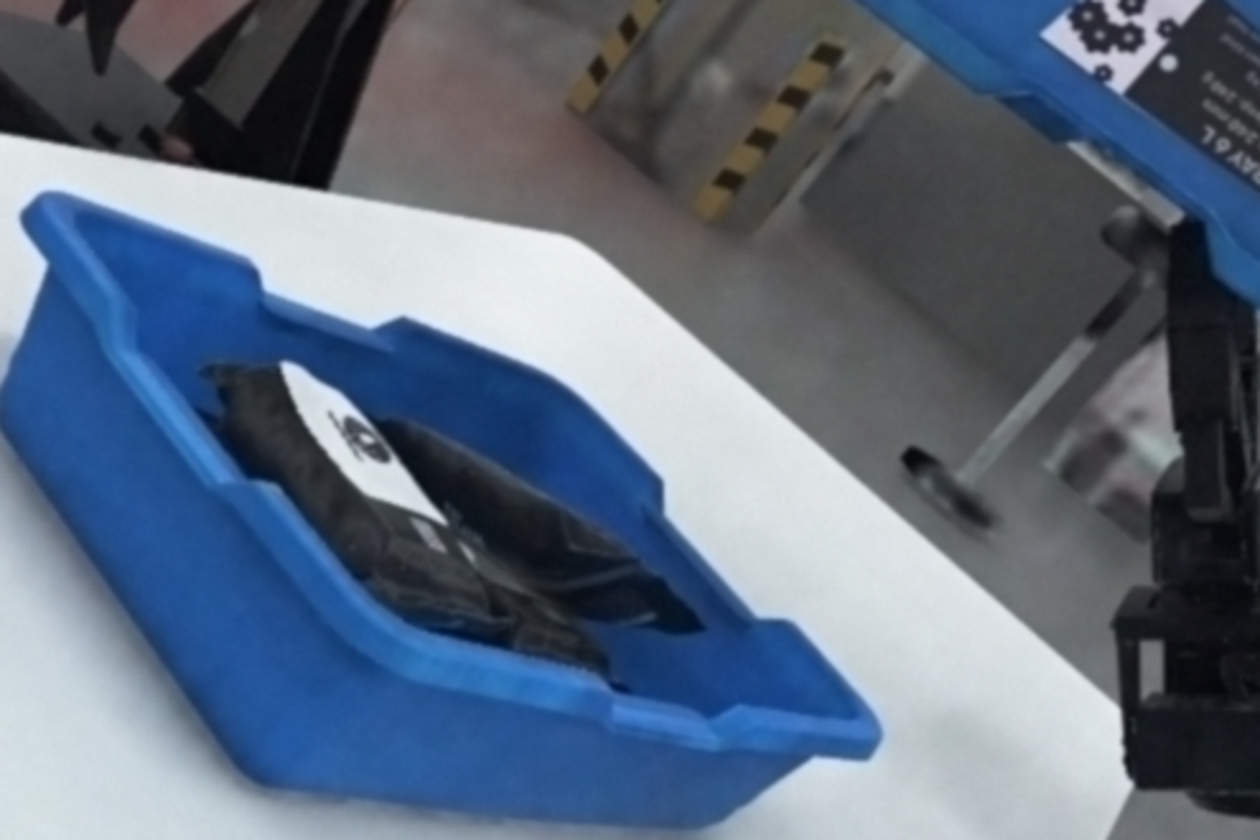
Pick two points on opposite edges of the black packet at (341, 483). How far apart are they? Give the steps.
True size ≈ 13.0 cm
Opposite edges: (219, 361), (486, 628)
Size in the image = √((486 − 219)² + (628 − 361)²) = 378 px
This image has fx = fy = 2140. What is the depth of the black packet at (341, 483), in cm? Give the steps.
Distance = focal length × true size / size in the image = 2140 × 13.0 / 378 = 73.6 cm
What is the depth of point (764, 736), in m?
0.753
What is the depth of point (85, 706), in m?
0.629
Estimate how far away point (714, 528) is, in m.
1.251
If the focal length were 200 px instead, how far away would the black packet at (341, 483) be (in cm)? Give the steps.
Distance = focal length × true size / size in the image = 200 × 13.0 / 378 = 6.9 cm
